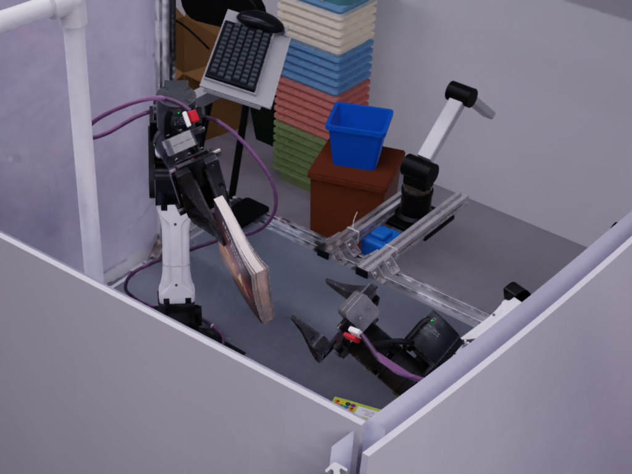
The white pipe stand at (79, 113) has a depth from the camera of 1.5 m.
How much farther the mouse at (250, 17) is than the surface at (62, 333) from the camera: 1.6 m.
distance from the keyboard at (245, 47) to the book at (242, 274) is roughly 0.9 m
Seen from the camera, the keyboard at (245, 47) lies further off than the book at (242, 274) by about 0.8 m.
